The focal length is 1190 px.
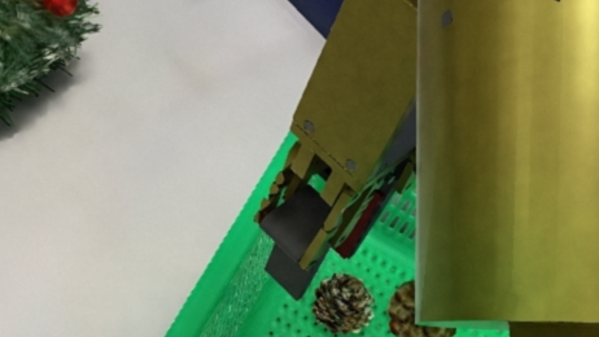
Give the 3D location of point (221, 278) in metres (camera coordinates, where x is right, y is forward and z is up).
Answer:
(-0.042, 0.627, -0.058)

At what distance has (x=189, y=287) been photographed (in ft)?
2.438

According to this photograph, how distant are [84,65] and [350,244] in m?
0.307

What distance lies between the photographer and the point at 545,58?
25.0 centimetres

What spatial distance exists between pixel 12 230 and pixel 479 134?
20.41 inches

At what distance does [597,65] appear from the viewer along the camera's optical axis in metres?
0.248

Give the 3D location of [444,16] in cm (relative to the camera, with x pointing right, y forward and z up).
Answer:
(3.2, 26.8, 3.4)

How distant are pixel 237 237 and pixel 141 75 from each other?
8.80 inches

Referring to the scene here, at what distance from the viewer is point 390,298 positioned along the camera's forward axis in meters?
0.780

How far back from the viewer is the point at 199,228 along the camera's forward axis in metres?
0.771

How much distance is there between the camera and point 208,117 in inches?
32.53

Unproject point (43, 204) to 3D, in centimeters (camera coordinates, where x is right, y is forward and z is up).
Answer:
(-16.2, 74.2, -2.2)

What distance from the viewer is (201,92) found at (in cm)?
83.7

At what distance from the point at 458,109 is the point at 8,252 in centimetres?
50.6

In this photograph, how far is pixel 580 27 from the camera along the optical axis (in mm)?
250

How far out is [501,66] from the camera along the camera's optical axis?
0.254 meters
